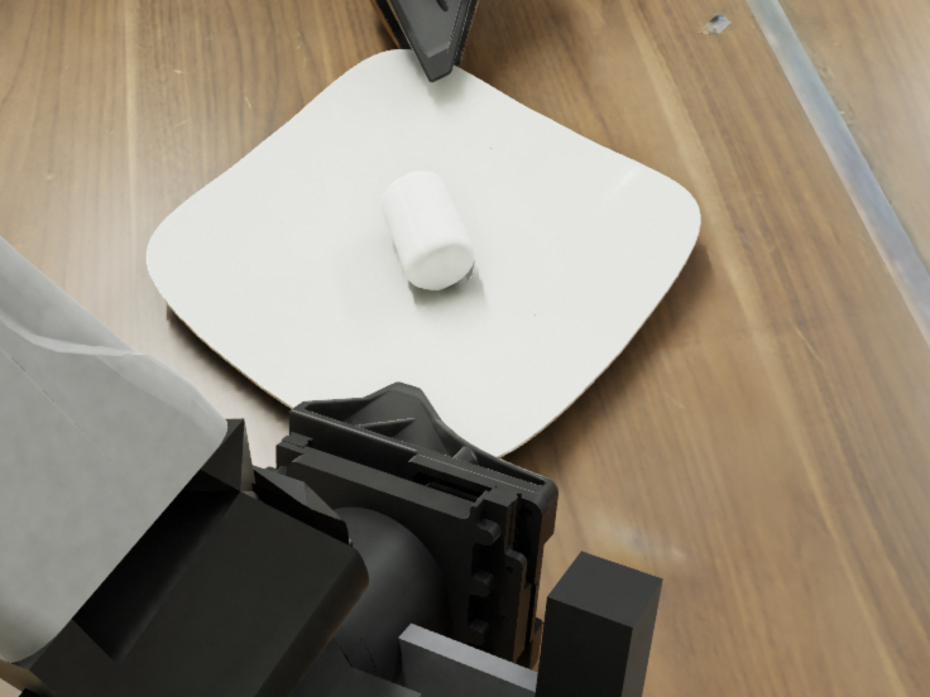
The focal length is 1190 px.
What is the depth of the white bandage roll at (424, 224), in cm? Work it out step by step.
Actual size ≈ 5.5 cm
Endpoints: (406, 174), (448, 285)
Size in pixels = sqrt((448 - 406)^2 + (285 - 174)^2) = 119 px
Depth = focal length * actual size / size in pixels = 1190 * 5.5 / 119 = 55.0 cm
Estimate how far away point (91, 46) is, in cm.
65.4
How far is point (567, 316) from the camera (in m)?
0.541
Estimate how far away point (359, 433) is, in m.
0.407
